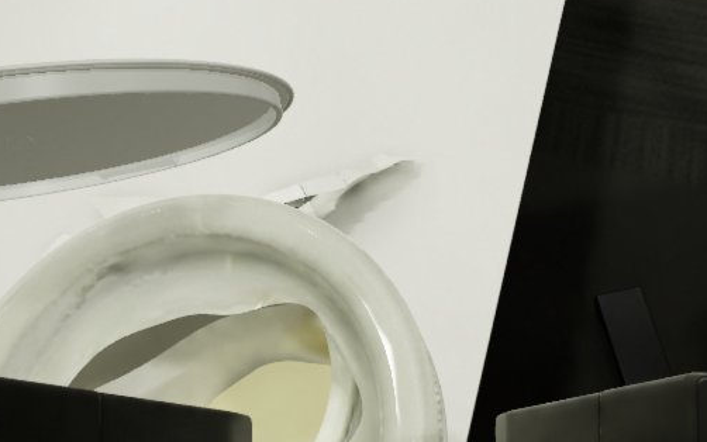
**For my depth test, please say which of the white tissue seen at (314,201) and the point at (93,341) is the farther object. Reply in plain English.**
The white tissue seen at (314,201) is more distant.

**Is the distance from the camera to the point at (292,124) greater than the distance to the point at (414,361)?**
yes

**For this image, determine the depth of the point at (69,48). [centimeters] Reply in plain English.**
Maybe 45.4 cm.

**how far away is the point at (214,9) from the camera in this shot
[centimeters] Reply in plain English.**
Its depth is about 45.6 cm.

**i need the depth for the point at (306,10)
[centimeters] Reply in plain English.**
About 44.9 cm from the camera.

**From where this photo was taken, how far away is the point at (375,193), in centimeters? Reply in plain English.**
The camera is 39.8 cm from the point at (375,193).

